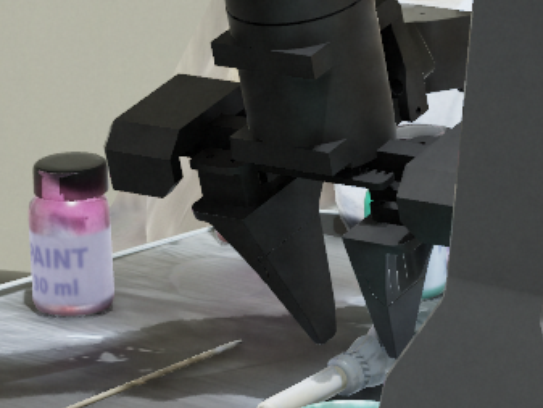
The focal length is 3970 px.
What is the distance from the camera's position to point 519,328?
1138 mm

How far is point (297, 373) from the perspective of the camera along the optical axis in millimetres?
1625

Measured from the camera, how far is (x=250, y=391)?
160.5 cm

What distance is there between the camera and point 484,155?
1.146m

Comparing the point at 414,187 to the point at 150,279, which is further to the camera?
the point at 150,279

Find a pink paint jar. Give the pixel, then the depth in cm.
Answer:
(79, 268), 170.0 cm

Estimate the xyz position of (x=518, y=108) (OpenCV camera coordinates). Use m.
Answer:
(0.071, -0.027, 1.137)

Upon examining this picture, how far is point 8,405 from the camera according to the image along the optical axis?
1.598m

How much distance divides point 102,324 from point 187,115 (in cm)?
15.0

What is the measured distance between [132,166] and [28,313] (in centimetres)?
15.6

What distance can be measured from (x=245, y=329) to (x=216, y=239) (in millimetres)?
139

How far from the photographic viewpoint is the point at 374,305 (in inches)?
61.36

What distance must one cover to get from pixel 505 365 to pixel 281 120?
1.308 ft

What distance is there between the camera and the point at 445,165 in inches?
59.09

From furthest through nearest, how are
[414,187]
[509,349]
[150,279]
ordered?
[150,279] > [414,187] > [509,349]

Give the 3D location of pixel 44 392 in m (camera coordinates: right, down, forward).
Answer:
(-0.092, 0.077, 1.612)

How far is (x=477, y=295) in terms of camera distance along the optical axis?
45.23 inches

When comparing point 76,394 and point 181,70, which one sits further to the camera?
point 181,70
